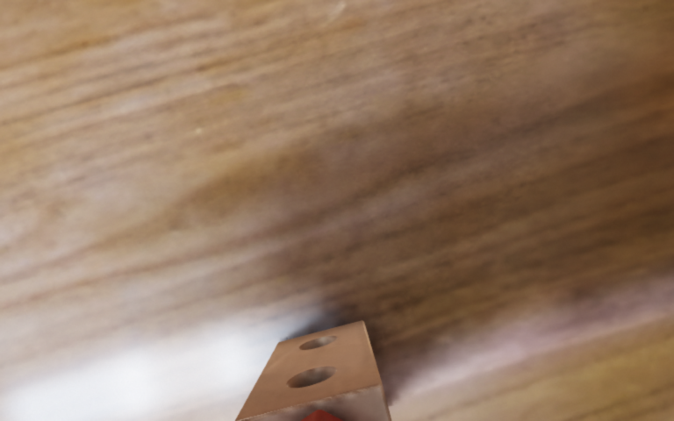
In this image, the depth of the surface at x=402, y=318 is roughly 14.3 centimetres.
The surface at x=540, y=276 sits 14.4 centimetres from the camera.
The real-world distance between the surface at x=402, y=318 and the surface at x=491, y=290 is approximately 3.1 centimetres.
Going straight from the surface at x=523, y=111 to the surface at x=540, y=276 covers 5.6 centimetres.
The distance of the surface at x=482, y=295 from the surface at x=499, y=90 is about 6.9 centimetres.
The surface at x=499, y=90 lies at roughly 14.8 centimetres from the camera.
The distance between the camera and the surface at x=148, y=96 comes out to 14.7 centimetres.
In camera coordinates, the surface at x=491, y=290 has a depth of 14.4 centimetres.
